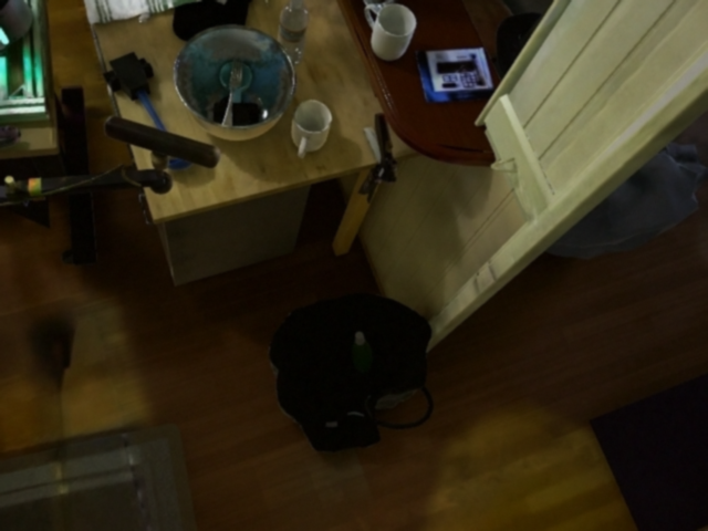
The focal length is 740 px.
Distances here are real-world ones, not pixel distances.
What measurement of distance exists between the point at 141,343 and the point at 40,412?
358mm

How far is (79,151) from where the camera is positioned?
2.445 metres

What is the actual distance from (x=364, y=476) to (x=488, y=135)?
1.257 m

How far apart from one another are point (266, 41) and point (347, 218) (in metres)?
0.811

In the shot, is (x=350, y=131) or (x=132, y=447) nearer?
(x=350, y=131)

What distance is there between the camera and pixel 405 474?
93.76 inches

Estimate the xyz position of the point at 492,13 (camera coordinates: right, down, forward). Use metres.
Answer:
(0.431, -0.782, 2.288)

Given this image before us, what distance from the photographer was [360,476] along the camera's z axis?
235.5 centimetres

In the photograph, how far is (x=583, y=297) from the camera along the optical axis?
2711 mm

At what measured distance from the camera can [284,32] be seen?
1.632 metres

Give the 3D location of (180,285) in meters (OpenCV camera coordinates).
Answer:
(-0.579, 0.068, 2.465)

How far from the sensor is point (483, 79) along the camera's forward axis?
1.631 metres

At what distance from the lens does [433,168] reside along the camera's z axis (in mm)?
1895

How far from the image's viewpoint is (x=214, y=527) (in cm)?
222.9

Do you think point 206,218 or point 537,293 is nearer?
point 206,218

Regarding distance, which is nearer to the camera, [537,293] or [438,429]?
[438,429]

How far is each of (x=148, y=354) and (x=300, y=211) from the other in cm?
70.7
